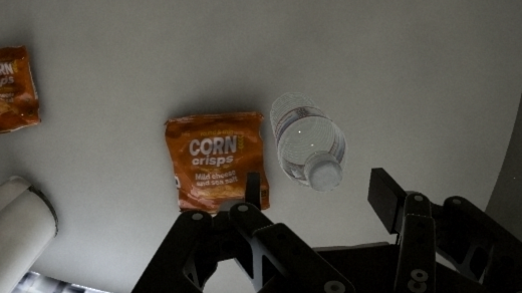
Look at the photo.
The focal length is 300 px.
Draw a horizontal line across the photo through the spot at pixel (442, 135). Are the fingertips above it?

no

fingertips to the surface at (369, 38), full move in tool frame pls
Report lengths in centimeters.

right: 12.1 cm, then up: 9.4 cm, then forward: 24.1 cm

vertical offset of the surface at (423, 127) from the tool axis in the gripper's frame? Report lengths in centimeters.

down: 3.2 cm

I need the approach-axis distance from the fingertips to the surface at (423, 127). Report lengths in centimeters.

about 24.5 cm

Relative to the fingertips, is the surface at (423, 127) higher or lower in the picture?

higher

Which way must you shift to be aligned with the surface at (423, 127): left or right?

right

